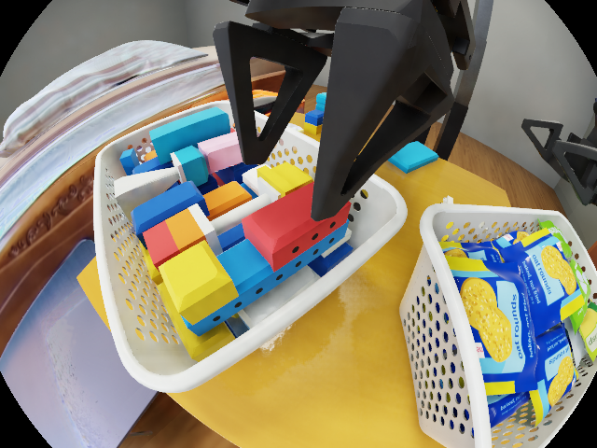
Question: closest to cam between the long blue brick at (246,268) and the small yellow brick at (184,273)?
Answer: the small yellow brick

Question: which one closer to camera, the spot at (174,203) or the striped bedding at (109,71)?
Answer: Pretty sure it's the spot at (174,203).

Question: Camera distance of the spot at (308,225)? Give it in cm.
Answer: I'd say 13.3 centimetres.

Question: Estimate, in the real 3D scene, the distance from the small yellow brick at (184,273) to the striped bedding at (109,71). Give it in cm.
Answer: ~89.9 centimetres

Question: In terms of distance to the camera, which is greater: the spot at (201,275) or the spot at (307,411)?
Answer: That would be the spot at (307,411).

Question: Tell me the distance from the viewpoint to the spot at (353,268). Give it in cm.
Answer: The spot at (353,268) sits about 11.6 centimetres away.

